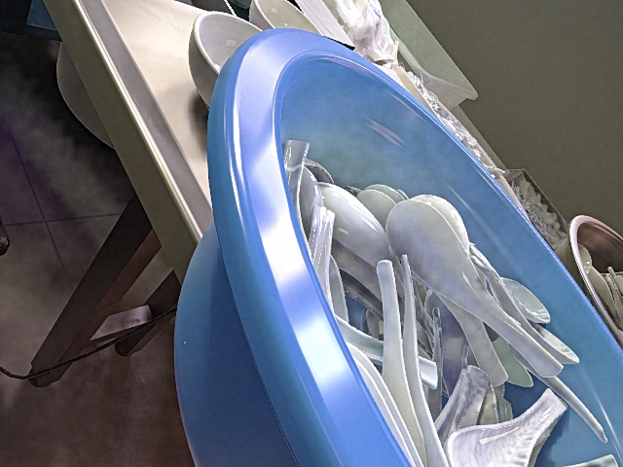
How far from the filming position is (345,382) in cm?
8.6

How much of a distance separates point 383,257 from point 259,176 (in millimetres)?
147

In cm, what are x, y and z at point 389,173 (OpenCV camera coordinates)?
(5.8, -4.5, 31.9)

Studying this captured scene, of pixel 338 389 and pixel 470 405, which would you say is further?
pixel 470 405

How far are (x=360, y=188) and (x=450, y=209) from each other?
91mm

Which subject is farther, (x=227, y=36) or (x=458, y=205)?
(x=227, y=36)

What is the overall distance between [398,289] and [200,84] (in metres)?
0.201

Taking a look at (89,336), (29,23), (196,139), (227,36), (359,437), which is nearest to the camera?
(359,437)

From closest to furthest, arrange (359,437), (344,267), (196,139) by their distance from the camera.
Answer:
(359,437), (344,267), (196,139)

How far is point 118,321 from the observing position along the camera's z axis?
3.041 ft

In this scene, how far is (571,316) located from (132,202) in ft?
1.716

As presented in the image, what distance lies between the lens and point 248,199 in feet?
0.326

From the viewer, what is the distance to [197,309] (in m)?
0.163

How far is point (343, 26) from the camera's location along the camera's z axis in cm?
110.0

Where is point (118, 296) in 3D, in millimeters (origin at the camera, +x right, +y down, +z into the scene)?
(-320, 104, 710)

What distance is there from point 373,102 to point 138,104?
0.153 m

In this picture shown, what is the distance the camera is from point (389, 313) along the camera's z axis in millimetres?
194

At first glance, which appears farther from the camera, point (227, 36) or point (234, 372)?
point (227, 36)

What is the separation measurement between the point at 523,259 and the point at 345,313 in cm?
18.9

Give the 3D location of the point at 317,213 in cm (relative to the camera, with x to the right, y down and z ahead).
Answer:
(0.3, -1.0, 21.7)

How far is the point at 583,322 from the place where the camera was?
30.7cm

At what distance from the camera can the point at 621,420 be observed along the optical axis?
10.52 inches

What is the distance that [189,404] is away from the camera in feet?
0.524
